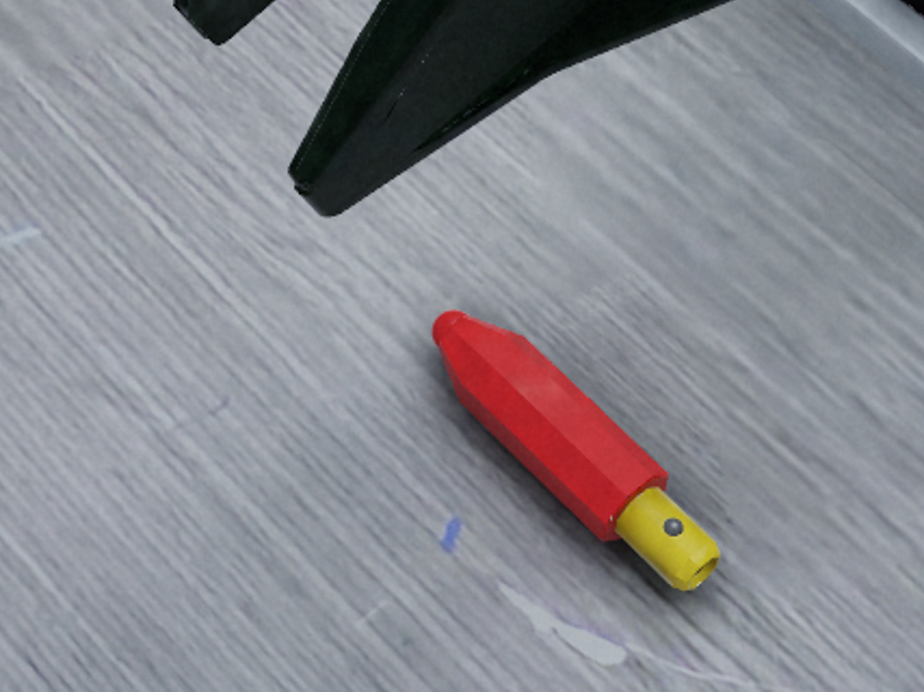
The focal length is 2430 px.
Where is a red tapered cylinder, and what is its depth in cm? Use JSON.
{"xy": [565, 418], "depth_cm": 47.3}
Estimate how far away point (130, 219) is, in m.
0.519
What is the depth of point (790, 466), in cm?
48.9
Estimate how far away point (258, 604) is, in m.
0.466
